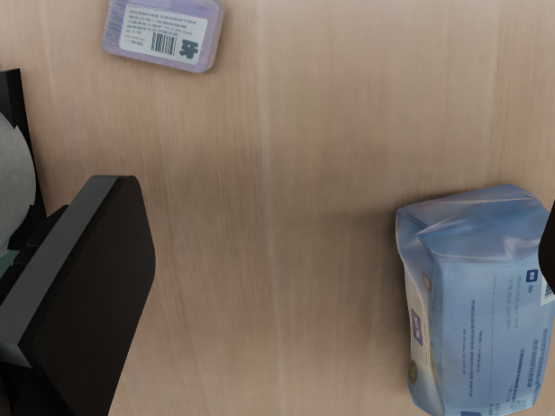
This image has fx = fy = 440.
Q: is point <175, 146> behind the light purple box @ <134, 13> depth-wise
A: yes
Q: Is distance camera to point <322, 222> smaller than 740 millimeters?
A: yes
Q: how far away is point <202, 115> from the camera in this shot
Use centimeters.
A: 33.7 centimeters
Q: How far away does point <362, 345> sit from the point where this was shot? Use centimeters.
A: 42.6 centimeters
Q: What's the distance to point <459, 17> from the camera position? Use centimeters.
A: 29.2 centimeters
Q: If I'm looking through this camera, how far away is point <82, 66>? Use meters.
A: 0.325 meters
